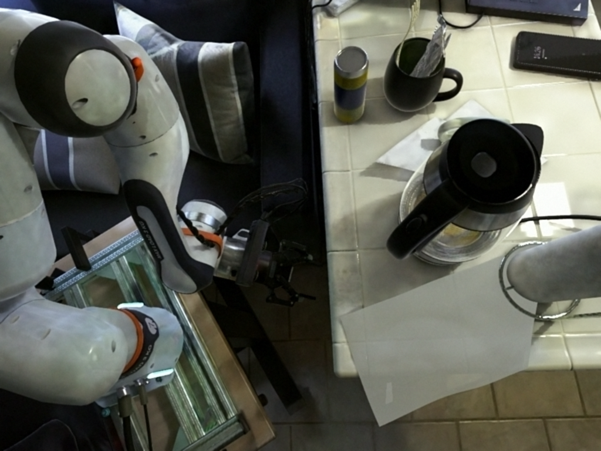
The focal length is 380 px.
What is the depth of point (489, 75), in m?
0.75
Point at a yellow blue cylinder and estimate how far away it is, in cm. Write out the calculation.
Position in the image: (351, 80)
Edge pixels: (334, 83), (366, 83)
Apparent size = 366 - 334 = 32 px
True size ≈ 5.6 cm
Distance from the camera = focal length · true size / apparent size = 380 · 5.6 / 32 = 66.5 cm
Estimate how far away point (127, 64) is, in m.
0.37
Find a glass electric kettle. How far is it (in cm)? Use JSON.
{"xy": [463, 172], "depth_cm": 42.6}
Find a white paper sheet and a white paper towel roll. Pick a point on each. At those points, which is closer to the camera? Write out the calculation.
White paper sheet: at (402, 337), depth ≈ 61.5 cm
White paper towel roll: at (539, 280), depth ≈ 54.4 cm
Compare the depths: 54.4 < 61.5
Answer: white paper towel roll
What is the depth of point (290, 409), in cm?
135.2
